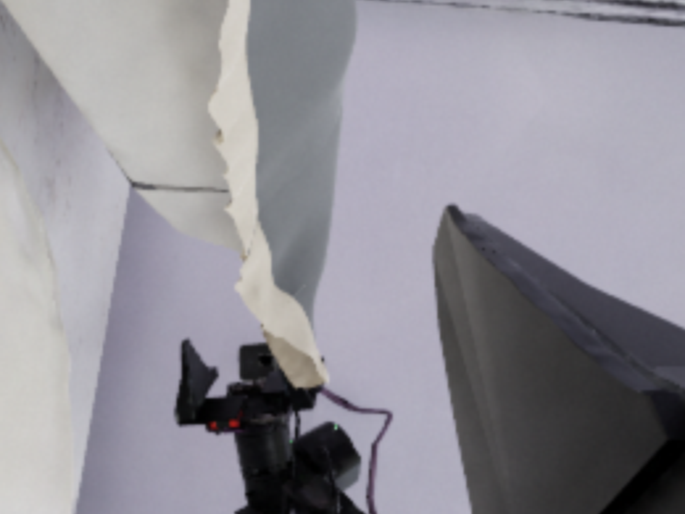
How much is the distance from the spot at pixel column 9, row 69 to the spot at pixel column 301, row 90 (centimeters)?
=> 29.1
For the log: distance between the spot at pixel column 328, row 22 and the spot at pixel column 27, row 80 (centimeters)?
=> 34.1
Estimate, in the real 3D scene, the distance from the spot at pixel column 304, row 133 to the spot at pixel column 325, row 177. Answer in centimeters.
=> 10.2
